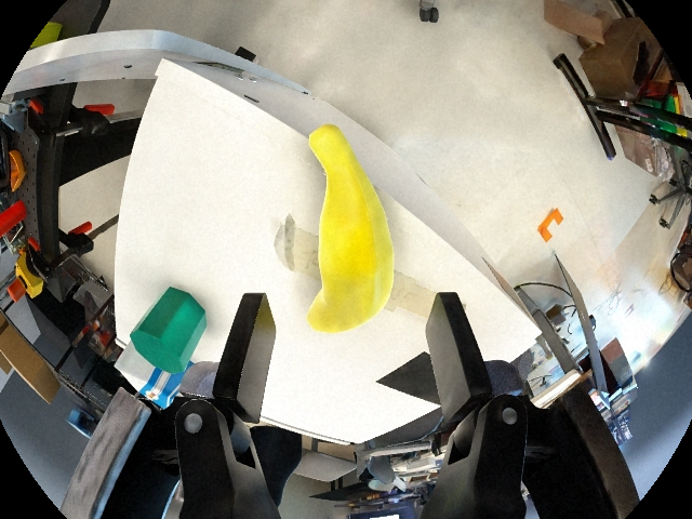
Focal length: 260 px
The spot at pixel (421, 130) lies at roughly 32.0 in from the camera.
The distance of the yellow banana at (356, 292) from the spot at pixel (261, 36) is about 38.7 in.
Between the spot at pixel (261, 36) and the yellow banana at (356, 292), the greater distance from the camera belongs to the spot at pixel (261, 36).
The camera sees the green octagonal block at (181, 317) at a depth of 5.1 in.
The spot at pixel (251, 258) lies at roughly 5.1 in from the camera.
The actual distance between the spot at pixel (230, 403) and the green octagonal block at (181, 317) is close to 3.9 in.
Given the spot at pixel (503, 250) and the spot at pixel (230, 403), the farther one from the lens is the spot at pixel (503, 250).
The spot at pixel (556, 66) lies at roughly 23.5 in from the camera.
